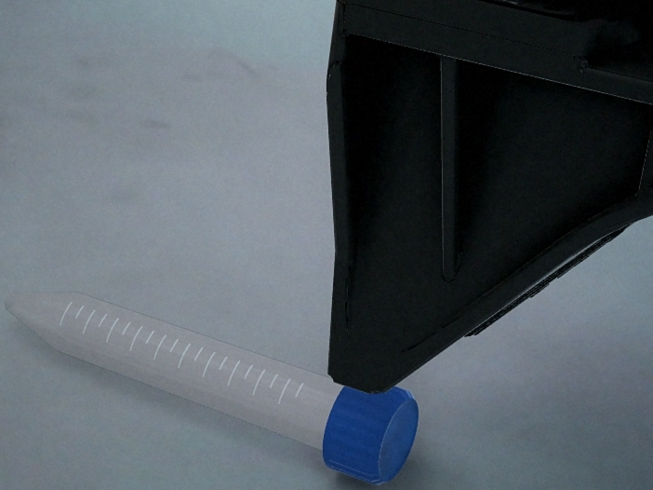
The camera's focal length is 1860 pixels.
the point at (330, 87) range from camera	33.9 centimeters
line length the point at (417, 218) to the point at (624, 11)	5.6 centimeters
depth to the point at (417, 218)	35.4 centimeters
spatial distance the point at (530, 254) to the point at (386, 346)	3.8 centimeters
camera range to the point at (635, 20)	33.0 centimeters
